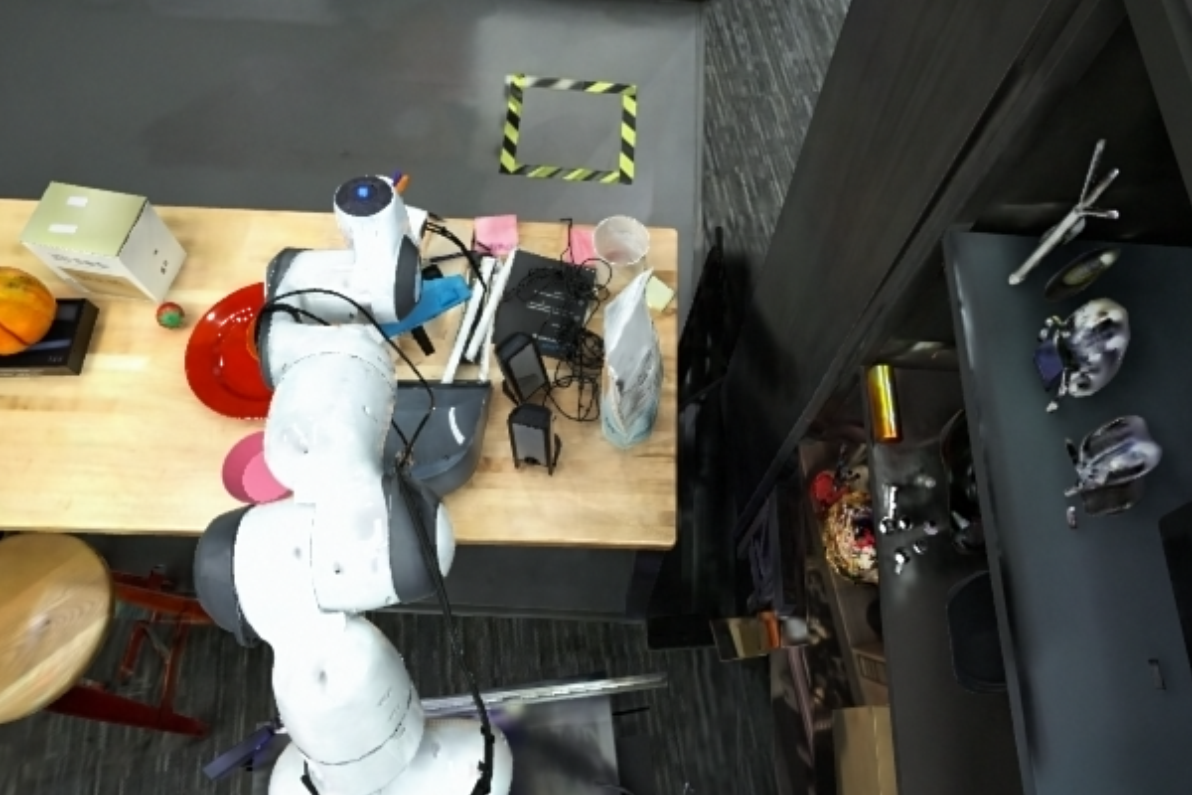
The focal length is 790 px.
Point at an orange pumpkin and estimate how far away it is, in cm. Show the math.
Location: (10, 301)
Edges: (0, 266), (0, 353)
Span in the image = 353 − 266 = 87 px
True span ≈ 13.7 cm
Distance = focal length × true span ÷ span in the image = 790 × 13.7 ÷ 87 = 124.4 cm
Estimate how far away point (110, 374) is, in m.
1.321
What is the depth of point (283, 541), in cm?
66.6
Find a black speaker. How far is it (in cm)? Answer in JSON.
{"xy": [523, 424], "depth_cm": 114.1}
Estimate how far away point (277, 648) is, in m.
0.676
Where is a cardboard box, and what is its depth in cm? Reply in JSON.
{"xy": [60, 229], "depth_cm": 126.1}
